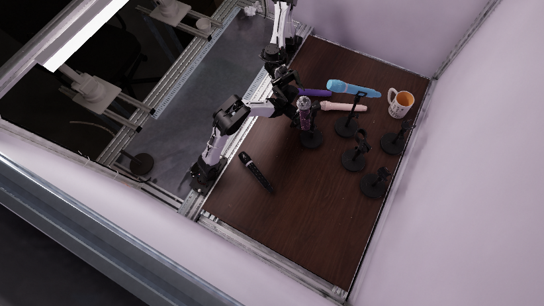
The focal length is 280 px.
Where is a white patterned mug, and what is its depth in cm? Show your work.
Location: (395, 111)
Endpoints: (401, 91), (401, 118)
Size in the image = 118 - 91 = 27 px
True size: about 13.6 cm
Depth = focal length * true size / size in the image = 280 * 13.6 / 27 = 141.0 cm
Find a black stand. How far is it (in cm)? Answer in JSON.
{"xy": [317, 140], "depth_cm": 135.8}
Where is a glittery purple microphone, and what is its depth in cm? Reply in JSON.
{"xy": [303, 103], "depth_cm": 99.6}
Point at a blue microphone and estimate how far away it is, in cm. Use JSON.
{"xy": [332, 86], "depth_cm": 102.1}
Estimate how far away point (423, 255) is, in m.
0.703
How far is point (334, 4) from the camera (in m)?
1.456
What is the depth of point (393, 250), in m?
0.945
